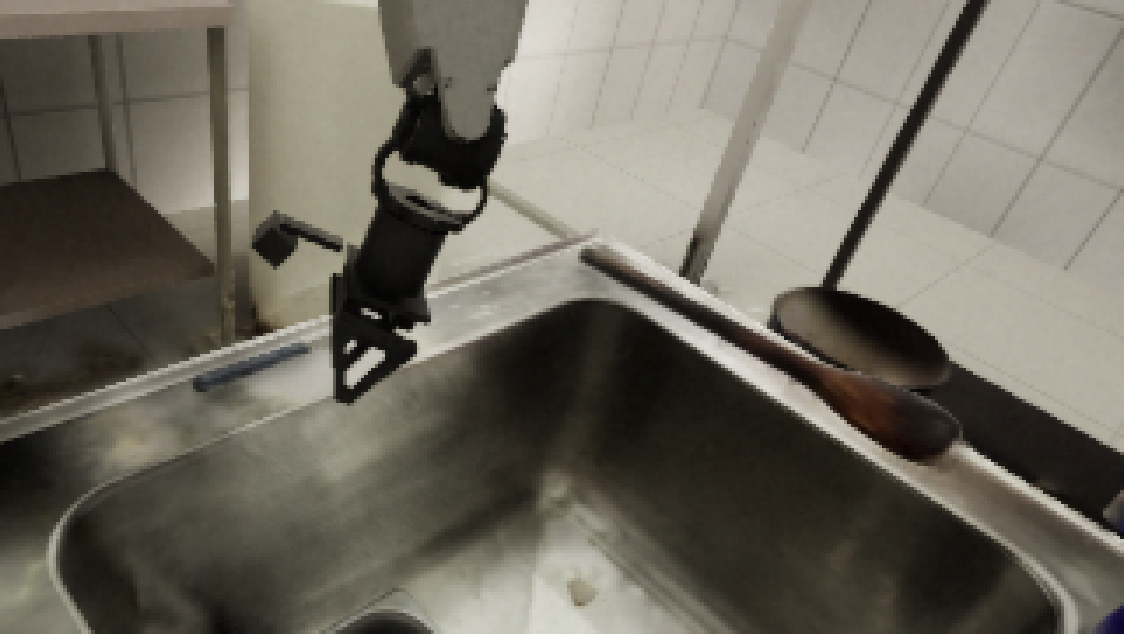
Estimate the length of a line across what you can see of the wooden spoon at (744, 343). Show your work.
Physical size ≈ 43.6 cm
Edges: (578, 260), (955, 449)
Size in the image = √((955 - 578)² + (449 - 260)²) = 422 px
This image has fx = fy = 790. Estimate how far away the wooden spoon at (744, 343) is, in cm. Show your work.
Distance = focal length · physical size / size in the image = 790 · 43.6 / 422 = 81.6 cm
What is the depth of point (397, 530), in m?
0.899
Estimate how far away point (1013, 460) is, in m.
1.387
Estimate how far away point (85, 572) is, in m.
0.586
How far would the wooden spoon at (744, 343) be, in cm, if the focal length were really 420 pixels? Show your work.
Distance = focal length · physical size / size in the image = 420 · 43.6 / 422 = 43.4 cm
